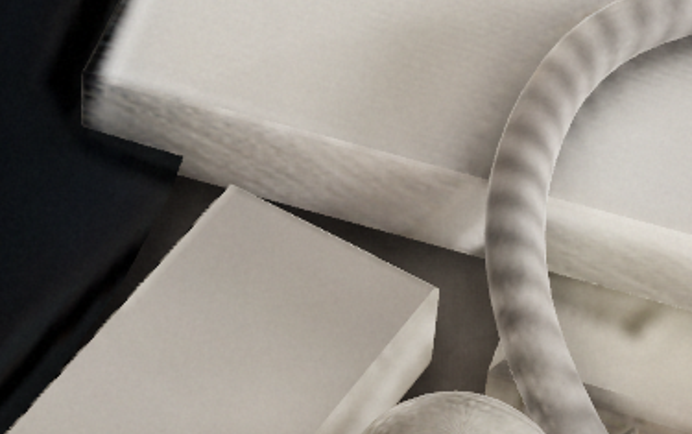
Q: I want to know how far pixel (133,383) is from the camera. Don't use digits.
A: forty-five centimetres
Q: Guess how far pixel (578,8) is from the lens. Don't use digits.
A: forty-nine centimetres
Q: Looking at this photo, what's the depth of pixel (72,13)? Don't use digits.
A: fifty centimetres
Q: What distance separates pixel (567,265) from pixel (72,13)? Don't use digits.
A: seven centimetres
Q: what is distance of pixel (632,263) to the camera
Don't use digits.
A: forty-seven centimetres
Q: Let me check the distance from pixel (133,383) to pixel (632,263). Don't use digits.
A: seven centimetres
